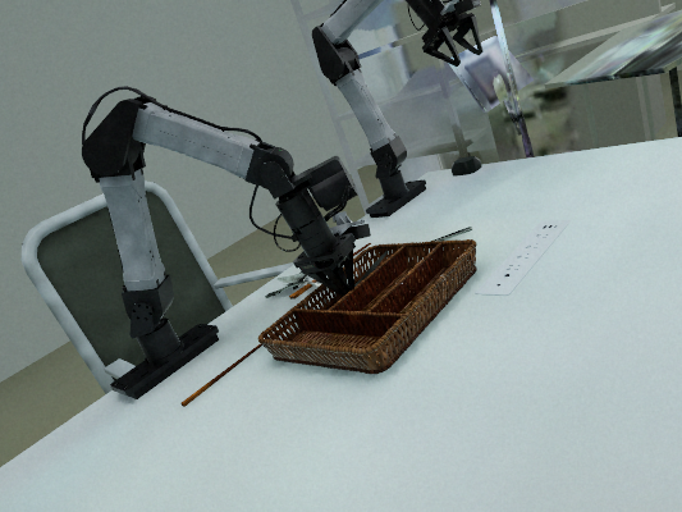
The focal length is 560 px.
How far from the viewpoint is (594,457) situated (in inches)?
19.88

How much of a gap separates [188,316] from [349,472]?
3.781 ft

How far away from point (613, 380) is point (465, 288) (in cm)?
33.5

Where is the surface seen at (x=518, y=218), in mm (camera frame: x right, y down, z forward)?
(353, -75, 1099)

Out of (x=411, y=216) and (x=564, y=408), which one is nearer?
(x=564, y=408)

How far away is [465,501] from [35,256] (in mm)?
1214

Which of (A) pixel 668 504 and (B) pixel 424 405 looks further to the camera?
(B) pixel 424 405

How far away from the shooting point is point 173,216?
1.678 m

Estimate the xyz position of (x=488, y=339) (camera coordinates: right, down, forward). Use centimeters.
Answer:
(19.7, 11.2, 74.2)

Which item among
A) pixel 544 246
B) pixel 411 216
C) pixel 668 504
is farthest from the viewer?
pixel 411 216

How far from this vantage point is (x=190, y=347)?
1008 millimetres

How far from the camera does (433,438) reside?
603mm

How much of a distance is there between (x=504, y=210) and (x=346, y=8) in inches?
23.38

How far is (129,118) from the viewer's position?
0.825 m

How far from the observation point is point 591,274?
2.636ft

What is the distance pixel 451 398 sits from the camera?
655mm

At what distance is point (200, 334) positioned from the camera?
104.3 centimetres

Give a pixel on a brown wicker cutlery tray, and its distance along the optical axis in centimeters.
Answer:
(369, 344), 83.1 centimeters
